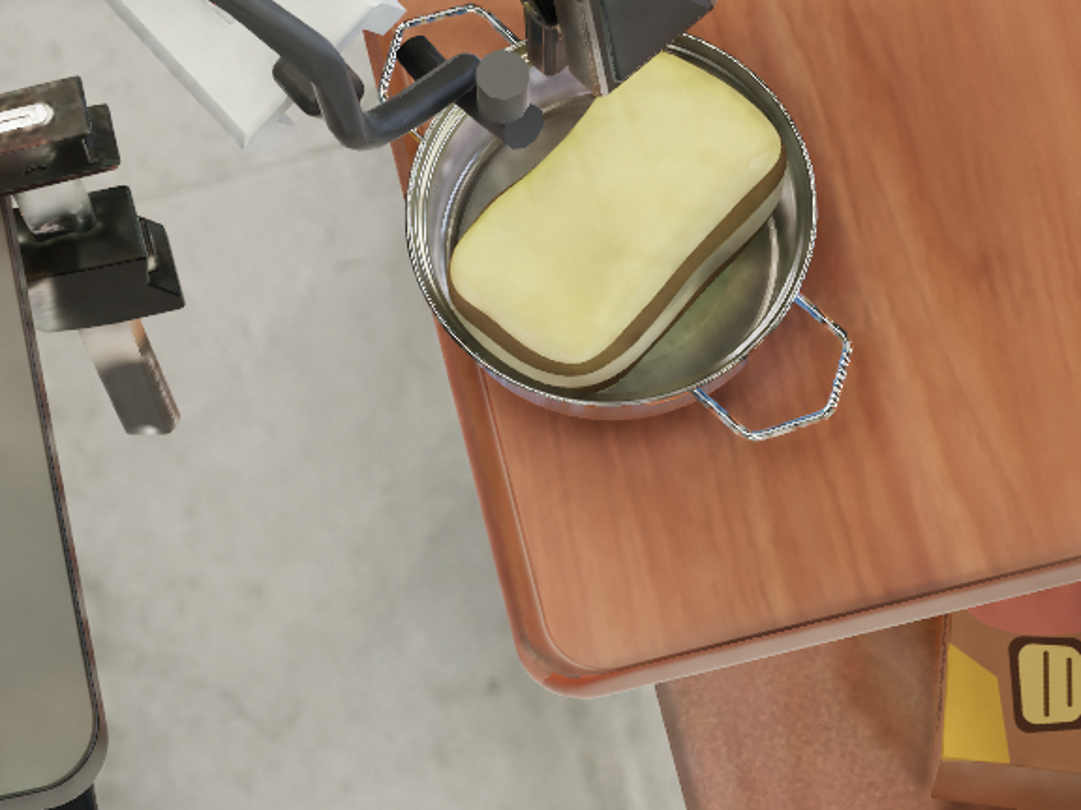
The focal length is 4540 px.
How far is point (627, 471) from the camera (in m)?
1.110
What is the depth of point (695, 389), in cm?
108.2
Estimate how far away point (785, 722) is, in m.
1.802
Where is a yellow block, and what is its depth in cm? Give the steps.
Location: (582, 252)
Edges: (492, 354), (746, 99)
Span in the image = √((746 − 492)² + (354 − 99)²) = 360 px
Physical span ≈ 8.6 cm
Depth = focal length × physical span ÷ span in the image = 4540 × 8.6 ÷ 360 = 108.5 cm
